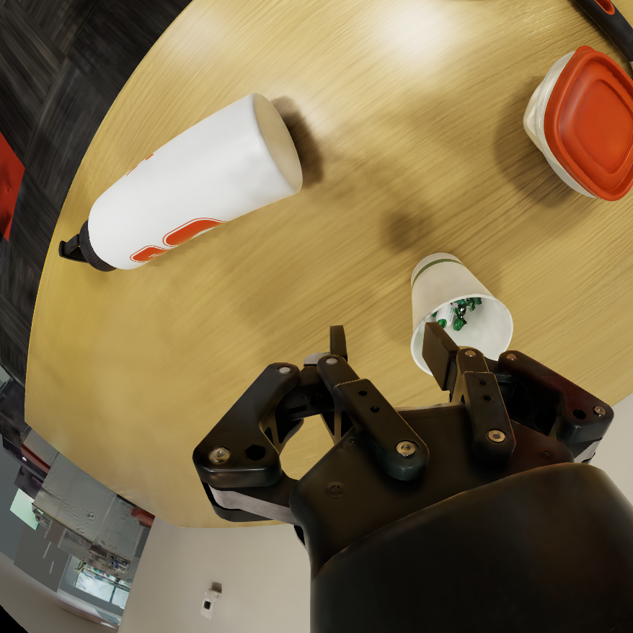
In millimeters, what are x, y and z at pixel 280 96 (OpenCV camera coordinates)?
(-36, -199, 233)

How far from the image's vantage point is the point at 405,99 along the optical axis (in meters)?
0.220

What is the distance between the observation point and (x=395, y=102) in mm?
224

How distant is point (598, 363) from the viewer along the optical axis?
35.9cm

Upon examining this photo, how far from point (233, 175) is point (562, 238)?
342 mm

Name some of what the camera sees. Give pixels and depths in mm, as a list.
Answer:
- white bottle (215, 181): 198 mm
- red lid (591, 119): 135 mm

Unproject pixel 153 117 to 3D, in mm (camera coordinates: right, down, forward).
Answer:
(-176, -205, 249)

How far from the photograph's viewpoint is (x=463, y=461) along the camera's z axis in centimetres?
7.1

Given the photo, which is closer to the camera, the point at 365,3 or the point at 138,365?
the point at 365,3

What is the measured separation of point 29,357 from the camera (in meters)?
0.567

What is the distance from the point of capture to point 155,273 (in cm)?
36.2

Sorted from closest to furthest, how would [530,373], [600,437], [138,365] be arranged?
[600,437]
[530,373]
[138,365]

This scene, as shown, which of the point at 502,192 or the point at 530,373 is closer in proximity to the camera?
the point at 530,373

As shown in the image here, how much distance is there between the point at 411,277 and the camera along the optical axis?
0.323m

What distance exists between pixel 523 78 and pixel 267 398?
33.3 cm

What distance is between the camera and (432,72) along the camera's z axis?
0.660 ft

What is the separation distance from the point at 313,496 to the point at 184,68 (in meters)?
0.348
